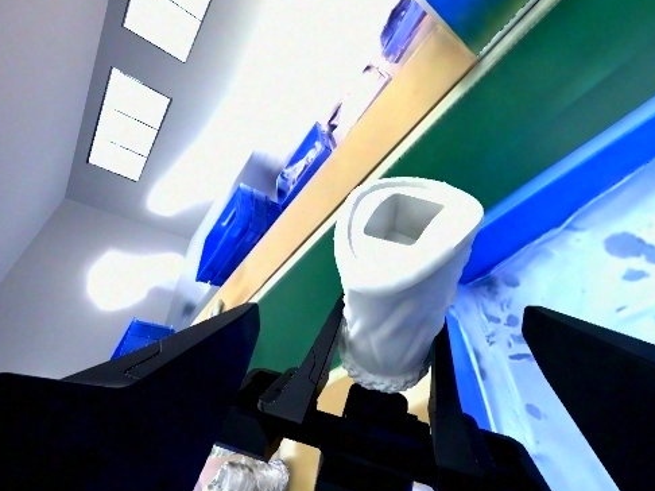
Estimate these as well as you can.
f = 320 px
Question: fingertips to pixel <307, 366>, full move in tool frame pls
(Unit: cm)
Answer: 3.8 left / 6.5 down / 6.2 forward

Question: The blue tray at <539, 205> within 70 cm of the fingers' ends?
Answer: yes

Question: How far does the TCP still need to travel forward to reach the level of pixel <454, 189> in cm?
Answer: 4.6

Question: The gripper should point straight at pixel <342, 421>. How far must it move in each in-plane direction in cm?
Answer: 1.8 left / 10.7 down

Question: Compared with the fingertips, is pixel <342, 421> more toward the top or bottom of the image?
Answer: bottom

